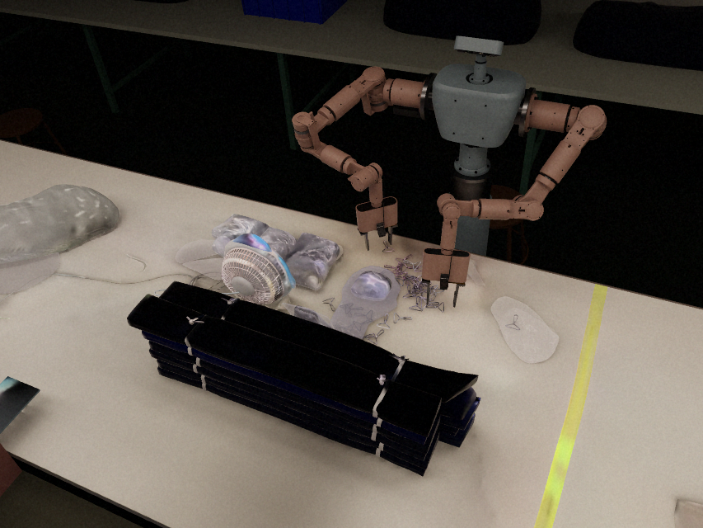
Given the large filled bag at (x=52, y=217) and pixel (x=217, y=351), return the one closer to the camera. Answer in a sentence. Between the large filled bag at (x=52, y=217) and pixel (x=217, y=351), the lens is nearest to pixel (x=217, y=351).
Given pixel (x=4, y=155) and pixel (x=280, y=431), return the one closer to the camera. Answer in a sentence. Between pixel (x=4, y=155) and pixel (x=280, y=431), the lens is nearest to pixel (x=280, y=431).
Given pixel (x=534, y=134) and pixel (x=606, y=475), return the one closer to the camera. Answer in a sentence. Between pixel (x=534, y=134) and pixel (x=606, y=475), the lens is nearest to pixel (x=606, y=475).
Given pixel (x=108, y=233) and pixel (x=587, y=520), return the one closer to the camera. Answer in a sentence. Between pixel (x=108, y=233) and pixel (x=587, y=520), the lens is nearest to pixel (x=587, y=520).
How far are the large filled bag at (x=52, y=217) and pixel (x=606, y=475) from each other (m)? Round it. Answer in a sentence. The distance from the large filled bag at (x=52, y=217) to pixel (x=606, y=475) is 2.2 metres.
